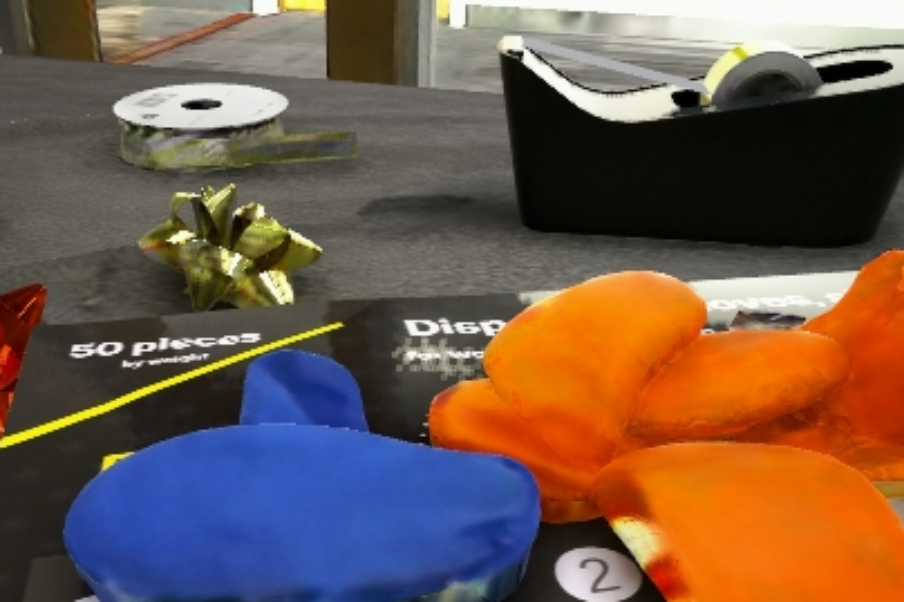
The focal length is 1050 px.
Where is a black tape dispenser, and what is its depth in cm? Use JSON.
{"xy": [726, 189], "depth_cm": 38.4}
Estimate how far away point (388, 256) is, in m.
0.389
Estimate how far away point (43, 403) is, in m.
0.179
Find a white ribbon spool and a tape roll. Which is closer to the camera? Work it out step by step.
White ribbon spool: at (180, 135), depth ≈ 46.7 cm
Tape roll: at (773, 68), depth ≈ 37.6 cm
Depths: 37.6 < 46.7
Answer: tape roll
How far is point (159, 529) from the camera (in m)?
0.128
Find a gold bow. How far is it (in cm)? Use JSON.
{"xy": [245, 274], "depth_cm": 33.5}
